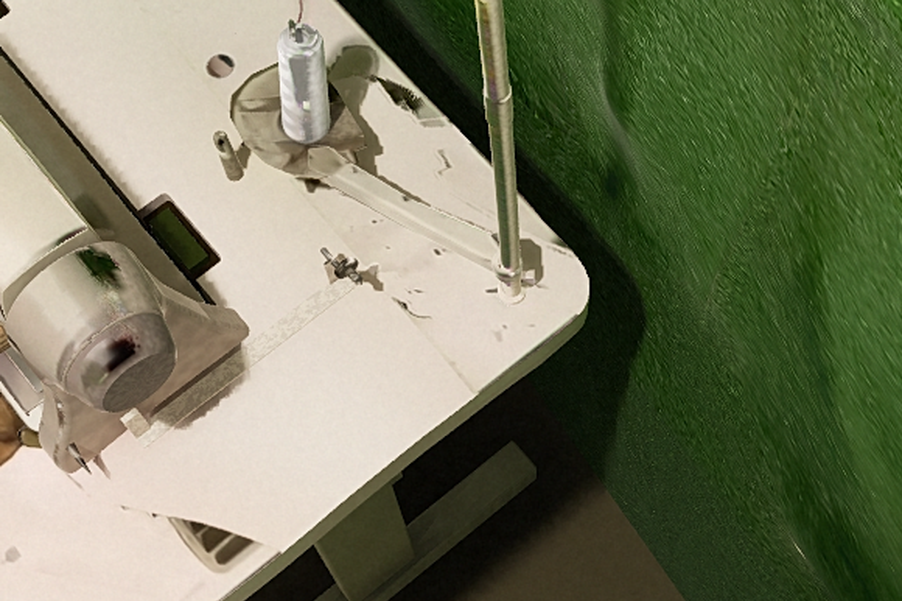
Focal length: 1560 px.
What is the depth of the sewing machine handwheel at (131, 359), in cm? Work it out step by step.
Real size ≈ 7.9 cm
Endpoints: (79, 399), (169, 331)
Apparent size = √((169 − 79)² + (399 − 331)²) = 113 px
Depth = focal length × real size / apparent size = 1560 × 7.9 / 113 = 109.1 cm
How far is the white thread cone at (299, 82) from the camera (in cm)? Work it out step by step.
Real size ≈ 3.8 cm
Endpoints: (279, 84), (326, 81)
Apparent size = √((326 − 279)² + (84 − 81)²) = 47 px
Depth = focal length × real size / apparent size = 1560 × 3.8 / 47 = 126.1 cm
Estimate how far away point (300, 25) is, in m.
1.240
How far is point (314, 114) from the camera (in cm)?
129.0
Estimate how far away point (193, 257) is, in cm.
133.8
